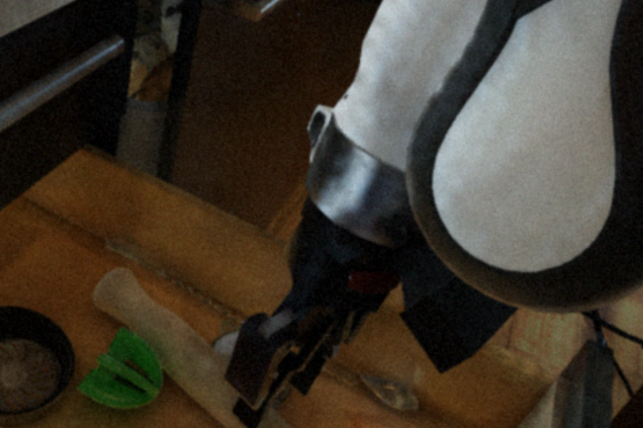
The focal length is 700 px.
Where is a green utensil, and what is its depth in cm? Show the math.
Location: (114, 362)
Endpoints: (108, 405), (148, 344)
Apparent span = √((148 − 108)² + (405 − 344)²) = 73 px
Physical span ≈ 5.1 cm
Distance from the camera = focal length × physical span ÷ apparent span = 700 × 5.1 ÷ 73 = 48.9 cm
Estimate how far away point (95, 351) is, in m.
0.573
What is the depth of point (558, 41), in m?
0.241
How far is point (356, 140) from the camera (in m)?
0.381
